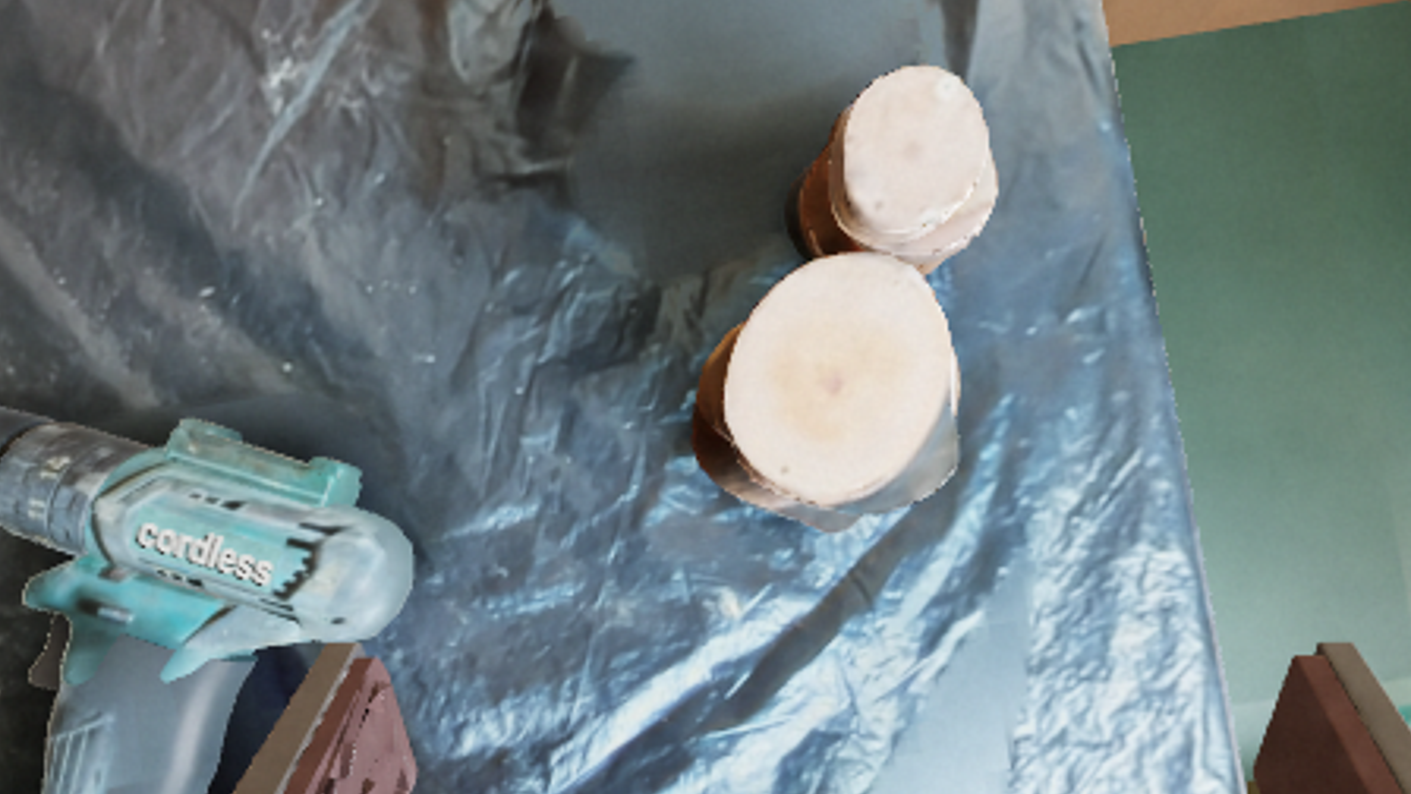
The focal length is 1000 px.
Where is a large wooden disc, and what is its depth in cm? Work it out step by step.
Pixel: (880, 392)
Edge pixels: (832, 255), (843, 512)
Span in the image = sqrt((843 - 832)^2 + (512 - 255)^2) = 257 px
True span ≈ 8.9 cm
Depth = focal length * true span / span in the image = 1000 * 8.9 / 257 = 34.6 cm
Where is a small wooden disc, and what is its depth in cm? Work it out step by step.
Pixel: (883, 149)
Edge pixels: (908, 66), (908, 239)
Span in the image = 239 - 66 = 173 px
True span ≈ 5.7 cm
Depth = focal length * true span / span in the image = 1000 * 5.7 / 173 = 32.9 cm
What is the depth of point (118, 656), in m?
0.35
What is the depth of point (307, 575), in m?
0.35
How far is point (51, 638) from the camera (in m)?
0.36
